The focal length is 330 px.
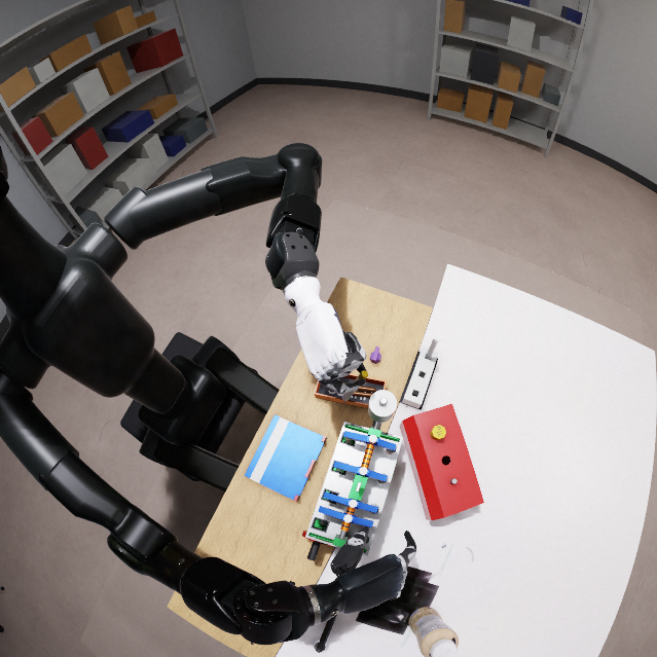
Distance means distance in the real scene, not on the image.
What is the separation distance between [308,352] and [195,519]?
1275 millimetres

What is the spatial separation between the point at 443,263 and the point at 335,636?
181.7 cm

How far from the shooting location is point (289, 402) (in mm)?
731

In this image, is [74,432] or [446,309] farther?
[74,432]

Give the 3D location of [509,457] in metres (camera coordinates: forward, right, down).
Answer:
(0.626, 0.398, 0.283)

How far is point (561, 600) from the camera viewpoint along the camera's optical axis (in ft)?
1.426

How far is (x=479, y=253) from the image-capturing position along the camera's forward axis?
1866 millimetres

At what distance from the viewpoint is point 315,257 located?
477 mm

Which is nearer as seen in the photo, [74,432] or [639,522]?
[639,522]

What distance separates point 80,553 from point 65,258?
173.0 centimetres

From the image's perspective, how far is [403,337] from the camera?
78.9 centimetres

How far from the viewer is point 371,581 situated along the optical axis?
323 mm

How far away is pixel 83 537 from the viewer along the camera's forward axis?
1.180 meters

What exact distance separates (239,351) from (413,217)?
1366 millimetres

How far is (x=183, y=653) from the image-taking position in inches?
35.76

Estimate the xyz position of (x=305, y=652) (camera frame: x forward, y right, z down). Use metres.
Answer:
(0.453, -0.046, 0.659)

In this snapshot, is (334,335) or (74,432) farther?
(74,432)
